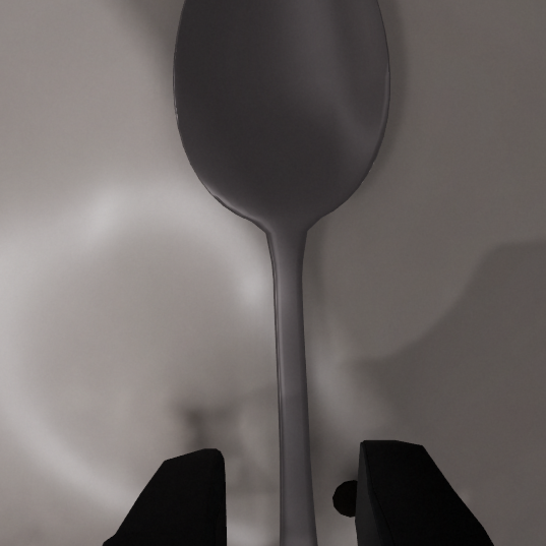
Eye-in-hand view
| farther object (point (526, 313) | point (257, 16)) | point (526, 313) |
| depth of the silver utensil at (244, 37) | 128 millimeters |
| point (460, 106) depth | 139 millimeters |
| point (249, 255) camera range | 141 millimeters |
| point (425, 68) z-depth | 136 millimeters |
